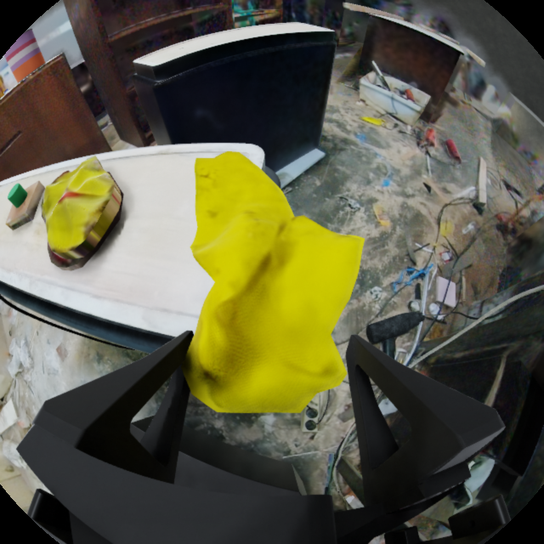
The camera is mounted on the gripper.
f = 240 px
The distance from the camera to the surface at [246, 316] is 10 centimeters.
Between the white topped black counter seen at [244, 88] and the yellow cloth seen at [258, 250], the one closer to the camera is the yellow cloth.
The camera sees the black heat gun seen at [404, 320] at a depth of 77 centimeters.
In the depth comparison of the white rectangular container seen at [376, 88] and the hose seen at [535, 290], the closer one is the hose.
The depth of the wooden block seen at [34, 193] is 21 centimeters.
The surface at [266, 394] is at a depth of 9 centimeters.
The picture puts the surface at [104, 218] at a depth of 18 centimeters.
